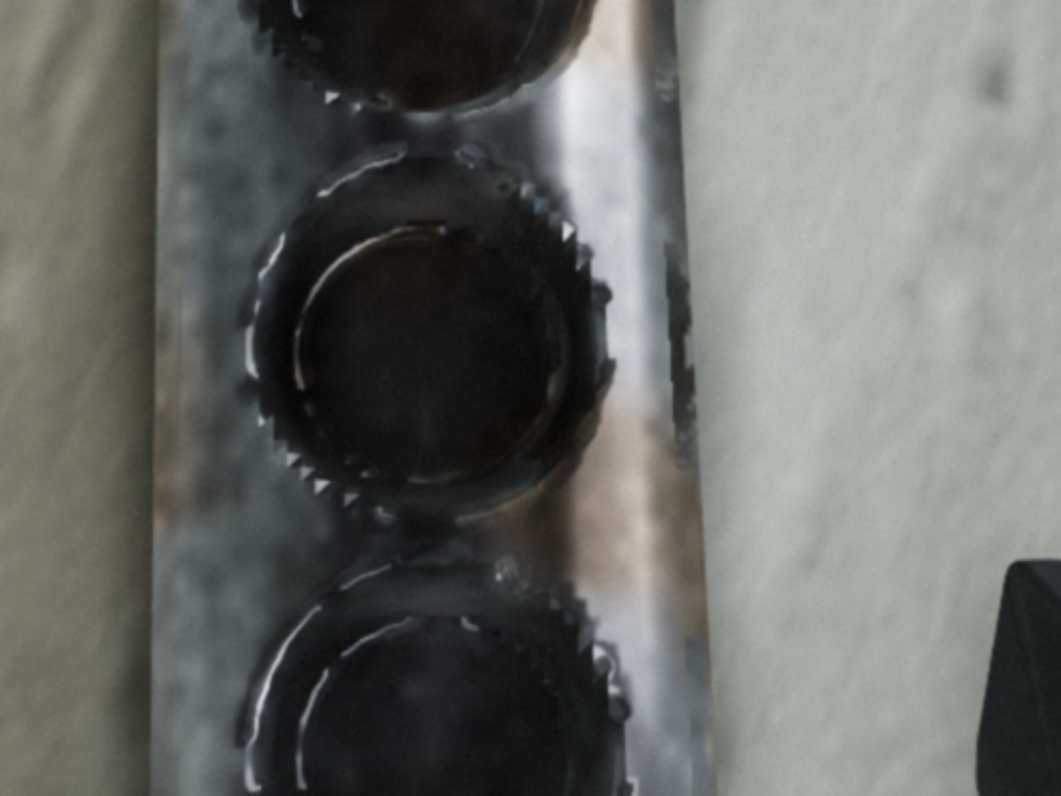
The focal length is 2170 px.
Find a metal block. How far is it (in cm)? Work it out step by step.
Position in the image: (328, 145)
Opposite edges: (155, 383), (693, 383)
Size in the image = 693 − 155 = 538 px
Physical size ≈ 3.2 cm
Distance = focal length × physical size / size in the image = 2170 × 3.2 / 538 = 12.9 cm
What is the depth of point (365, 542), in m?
0.119
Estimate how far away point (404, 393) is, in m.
0.128
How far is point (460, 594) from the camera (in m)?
0.122
